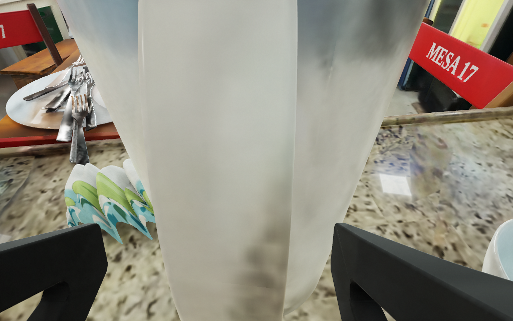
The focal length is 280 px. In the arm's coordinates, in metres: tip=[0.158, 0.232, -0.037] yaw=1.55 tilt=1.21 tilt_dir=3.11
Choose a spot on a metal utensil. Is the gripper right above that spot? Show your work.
Metal utensil: at (83, 156)
Going straight down, the gripper lands at: (229, 320)
Offset right in the image ≈ -0.215 m
Offset up in the image ≈ 0.245 m
Image right, in the arm's axes = (cos(yaw), sin(yaw)) = (cos(1.55), sin(1.55)) = (0.021, 1.000)
Image up, in the arm's axes = (-sin(yaw), cos(yaw)) = (-1.000, 0.021)
Move = offset right × image right + offset up × image up = -0.215 × (0.021, 1.000) + 0.245 × (-1.000, 0.021) = (-0.250, -0.210) m
New position = tip + move = (0.158, 0.232) + (-0.250, -0.210) = (-0.092, 0.022) m
Distance to move = √((-0.250)² + (-0.210)²) = 0.326 m
Lined up (within 0.02 m)? 0.326 ≥ 0.02, so no
